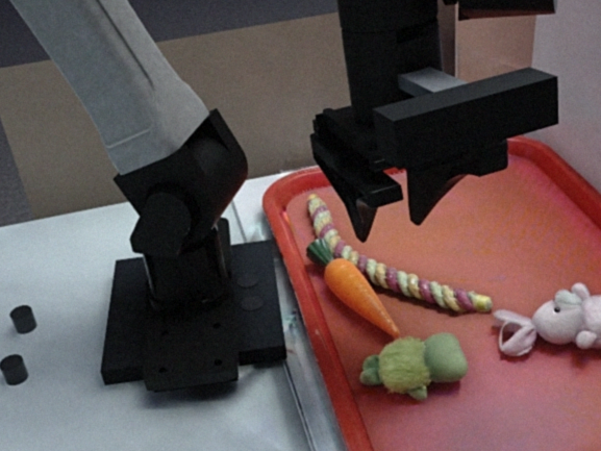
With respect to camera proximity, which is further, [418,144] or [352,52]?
[352,52]

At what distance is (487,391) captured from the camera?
542mm

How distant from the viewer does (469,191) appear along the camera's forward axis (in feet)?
2.47

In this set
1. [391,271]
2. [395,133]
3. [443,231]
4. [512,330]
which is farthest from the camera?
[443,231]

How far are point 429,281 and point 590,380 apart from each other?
0.508ft

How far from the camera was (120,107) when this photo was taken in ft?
1.70

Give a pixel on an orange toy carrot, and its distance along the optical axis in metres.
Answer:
(359,296), 0.604 metres

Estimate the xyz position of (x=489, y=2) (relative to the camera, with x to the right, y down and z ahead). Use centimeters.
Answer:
(9.8, -11.6, 40.3)

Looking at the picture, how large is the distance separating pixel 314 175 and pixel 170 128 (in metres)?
0.28

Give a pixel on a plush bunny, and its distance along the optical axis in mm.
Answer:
[595, 322], 545 mm

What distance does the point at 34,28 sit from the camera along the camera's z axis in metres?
0.51

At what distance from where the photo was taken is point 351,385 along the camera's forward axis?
1.829ft

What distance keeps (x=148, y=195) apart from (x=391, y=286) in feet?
0.69

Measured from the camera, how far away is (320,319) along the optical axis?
609 millimetres

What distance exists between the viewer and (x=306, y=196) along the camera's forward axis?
0.77m

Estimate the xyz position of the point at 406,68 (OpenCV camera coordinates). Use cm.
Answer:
(5.9, -8.8, 43.3)

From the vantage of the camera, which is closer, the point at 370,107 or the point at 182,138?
the point at 370,107

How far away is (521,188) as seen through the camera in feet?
2.46

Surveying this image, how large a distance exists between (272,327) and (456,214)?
22.5 centimetres
